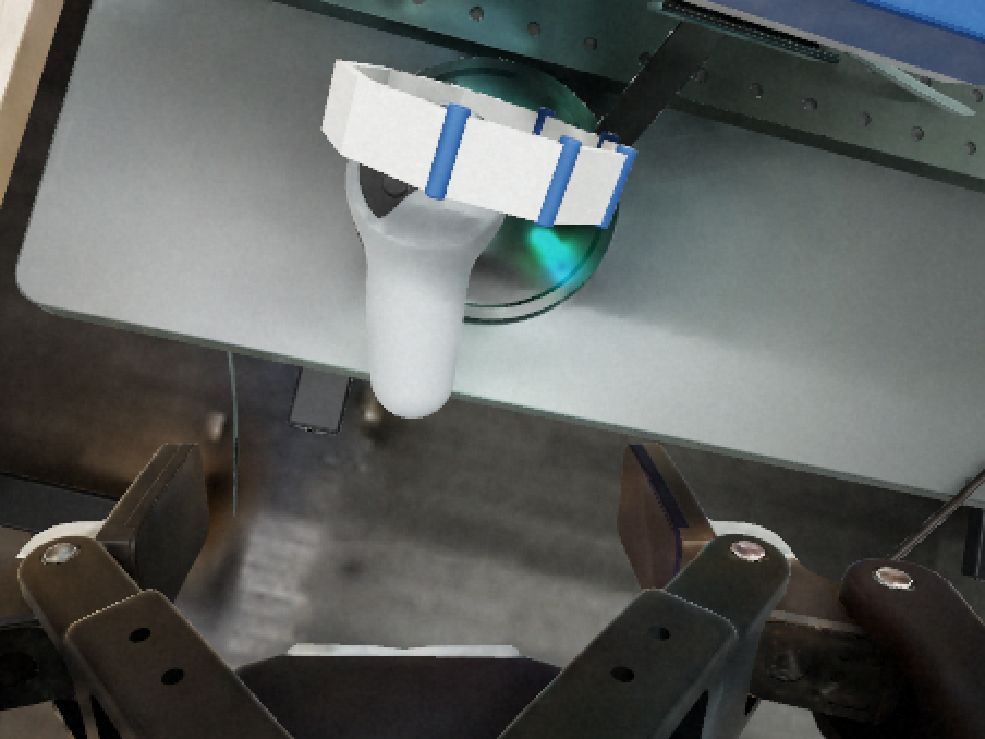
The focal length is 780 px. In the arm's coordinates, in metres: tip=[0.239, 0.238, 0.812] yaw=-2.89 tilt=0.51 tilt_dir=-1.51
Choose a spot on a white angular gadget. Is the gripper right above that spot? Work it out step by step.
White angular gadget: pixel (428, 190)
Where the gripper would land: (362, 466)
Gap right in the picture: about 0.004 m
Gap up in the picture: about 0.066 m
Picture right, in the arm's axes = (cos(yaw), sin(yaw)) = (cos(-2.89), sin(-2.89)) = (-0.969, -0.249)
Picture up, in the arm's axes = (-sin(yaw), cos(yaw)) = (0.249, -0.969)
Move = gap right * picture right + gap up * picture up = 0.004 * (-0.969, -0.249) + 0.066 * (0.249, -0.969) = (0.013, -0.065) m
Goal = tip + move = (0.239, 0.238) + (0.013, -0.065) = (0.252, 0.173) m
Distance to move = sqrt(0.013^2 + (-0.065)^2) = 0.066 m
Lined up (within 0.02 m)? 0.066 >= 0.02, so no
